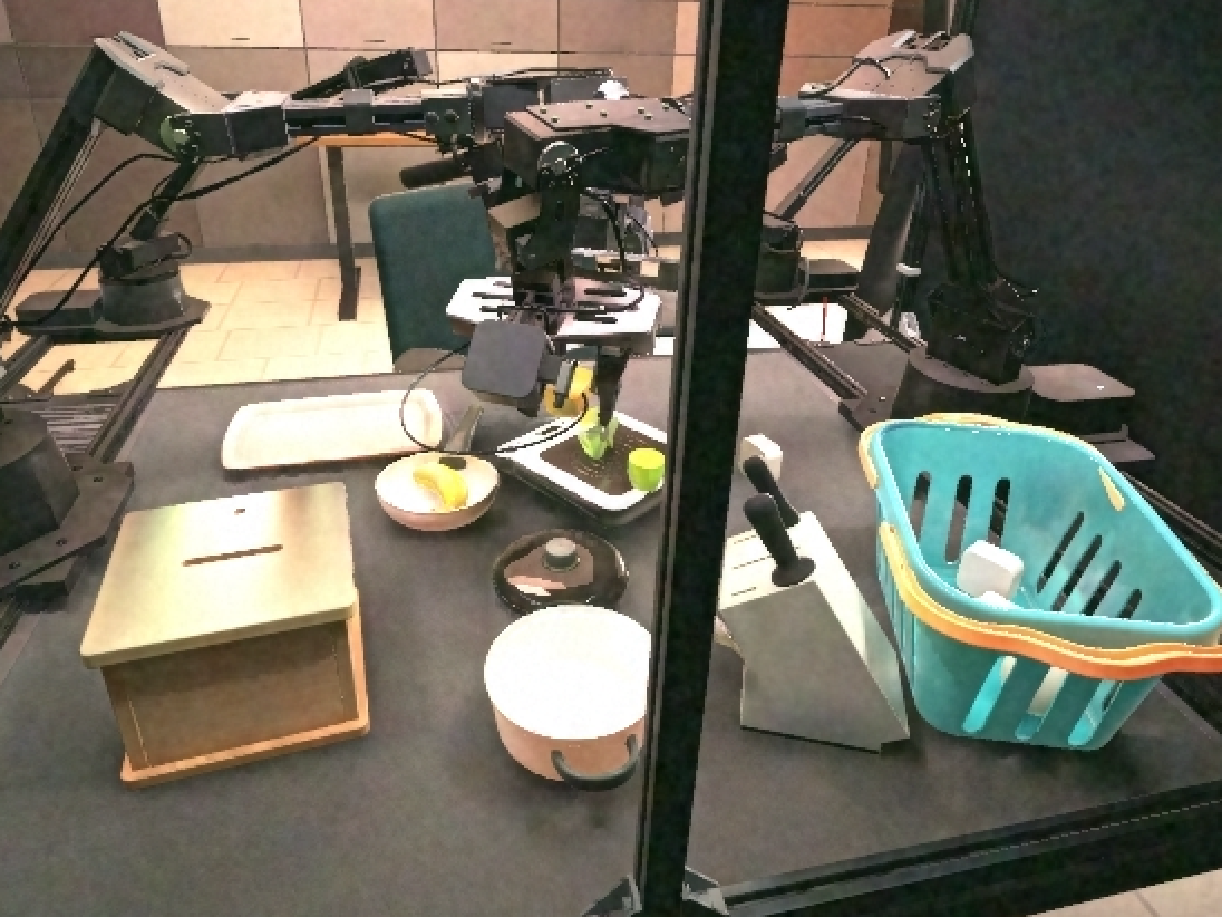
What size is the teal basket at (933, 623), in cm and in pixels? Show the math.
Actual size: about 24.7 cm
Edge pixels: (1036, 426), (1089, 749)
Size in pixels = sqrt((1089 - 1036)^2 + (749 - 426)^2) = 327 px
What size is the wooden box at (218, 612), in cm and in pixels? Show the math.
Actual size: about 17.8 cm
Edge pixels: (202, 502), (240, 764)
Size in pixels = sqrt((240 - 202)^2 + (764 - 502)^2) = 265 px
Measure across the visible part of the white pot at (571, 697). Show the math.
Actual size: about 12.0 cm
Edge pixels: (558, 780), (571, 600)
Size in pixels = sqrt((571 - 558)^2 + (780 - 600)^2) = 180 px
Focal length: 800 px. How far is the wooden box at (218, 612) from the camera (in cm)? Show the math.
Distance from the camera = focal length * actual size / size in pixels = 800 * 17.8 / 265 = 53.7 cm
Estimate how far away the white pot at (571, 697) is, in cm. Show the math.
Distance from the camera = focal length * actual size / size in pixels = 800 * 12.0 / 180 = 53.3 cm
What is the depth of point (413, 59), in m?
0.88
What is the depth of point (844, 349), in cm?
116.9
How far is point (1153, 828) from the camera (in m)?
0.47
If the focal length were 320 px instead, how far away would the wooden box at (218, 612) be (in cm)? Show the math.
Distance from the camera = focal length * actual size / size in pixels = 320 * 17.8 / 265 = 21.5 cm
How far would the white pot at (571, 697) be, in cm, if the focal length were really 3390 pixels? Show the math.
Distance from the camera = focal length * actual size / size in pixels = 3390 * 12.0 / 180 = 226.0 cm
